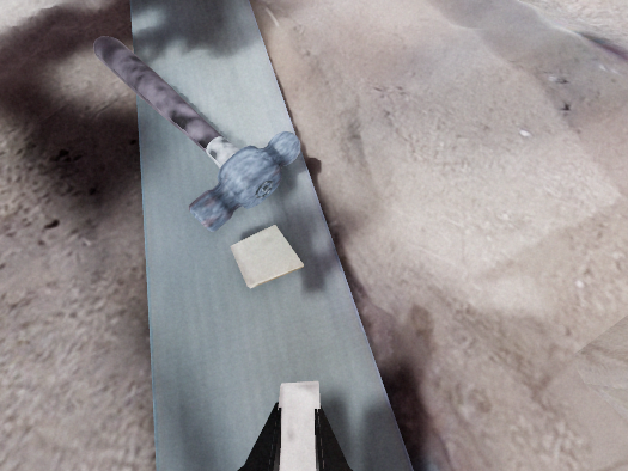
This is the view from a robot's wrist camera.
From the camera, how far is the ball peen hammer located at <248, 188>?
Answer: 15.6 cm
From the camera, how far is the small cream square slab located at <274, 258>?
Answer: 15.8 cm
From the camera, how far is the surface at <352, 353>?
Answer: 14.9 cm
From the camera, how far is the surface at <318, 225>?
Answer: 17.9 cm
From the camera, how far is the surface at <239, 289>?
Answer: 16.0 cm
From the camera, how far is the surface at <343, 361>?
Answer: 14.7 cm
